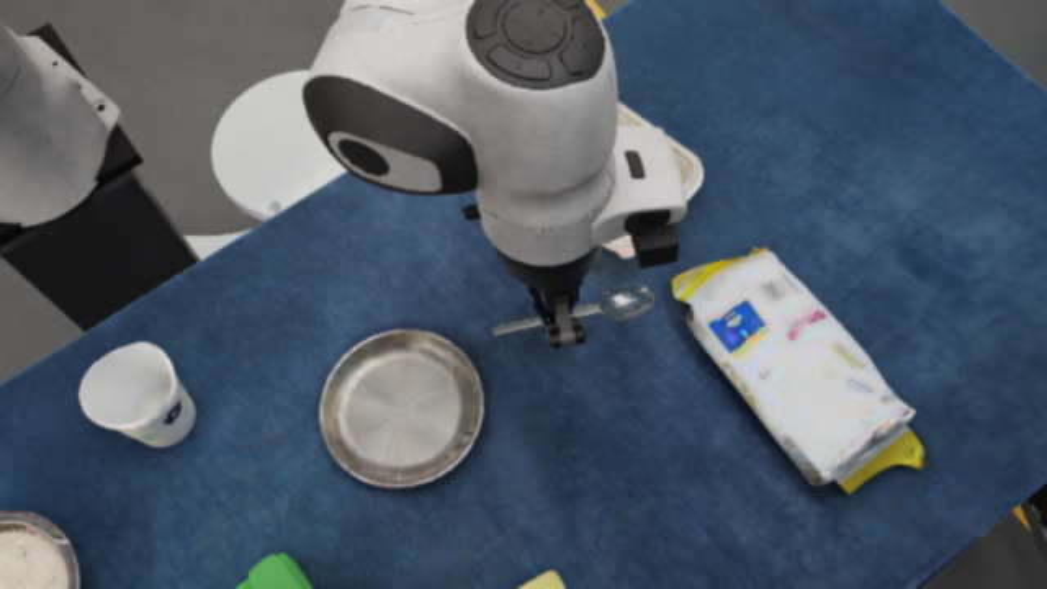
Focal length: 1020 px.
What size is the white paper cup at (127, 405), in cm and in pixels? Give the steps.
Real span: about 6.8 cm
Edge pixels: (96, 423), (178, 378)
Span in the image = sqrt((178 - 96)^2 + (423 - 378)^2) = 94 px
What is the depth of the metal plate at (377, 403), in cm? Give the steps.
Real span: about 13.8 cm
Edge pixels: (319, 408), (483, 408)
Span in the image = 483 - 319 = 164 px
Distance from the camera = focal length * real span / span in the image = 1020 * 13.8 / 164 = 85.8 cm
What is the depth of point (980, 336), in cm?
86.7
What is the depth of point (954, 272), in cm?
89.3
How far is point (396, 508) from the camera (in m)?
0.83
